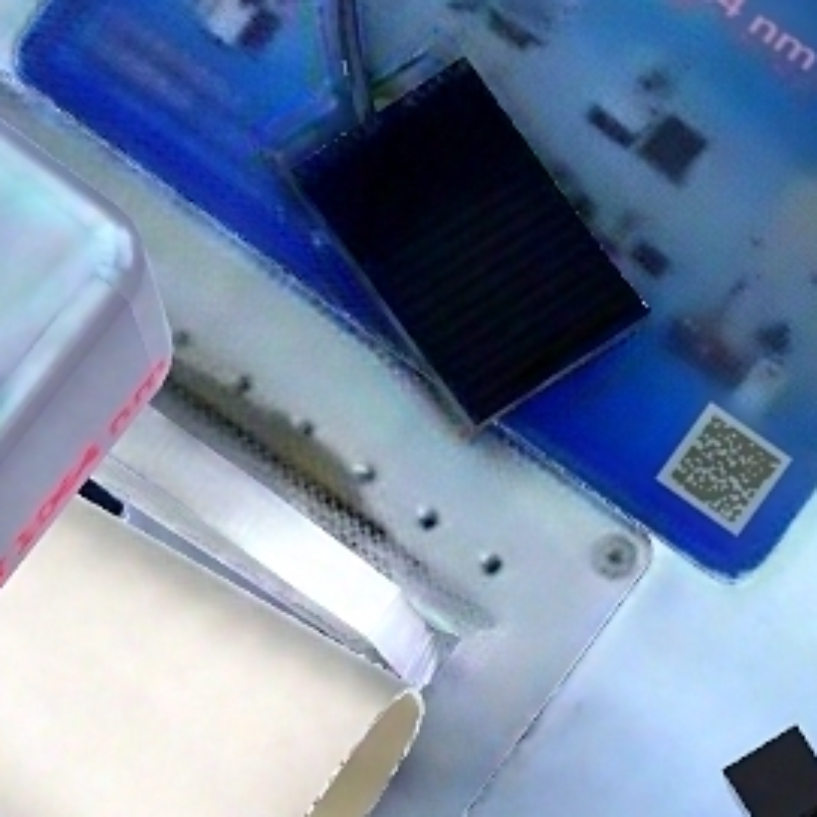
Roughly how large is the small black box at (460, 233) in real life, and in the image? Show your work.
Actual size ≈ 10.3 cm
Edge pixels: (373, 114), (563, 374)
Size in the image = sqrt((563 - 373)^2 + (374 - 114)^2) = 322 px
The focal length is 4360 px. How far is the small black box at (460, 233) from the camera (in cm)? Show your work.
Distance = focal length * actual size / size in the image = 4360 * 10.3 / 322 = 139.5 cm
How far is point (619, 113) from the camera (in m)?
1.386
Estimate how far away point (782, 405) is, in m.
1.370
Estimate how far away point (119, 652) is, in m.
1.252
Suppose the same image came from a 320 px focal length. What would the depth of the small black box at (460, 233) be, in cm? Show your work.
Distance = focal length * actual size / size in the image = 320 * 10.3 / 322 = 10.2 cm
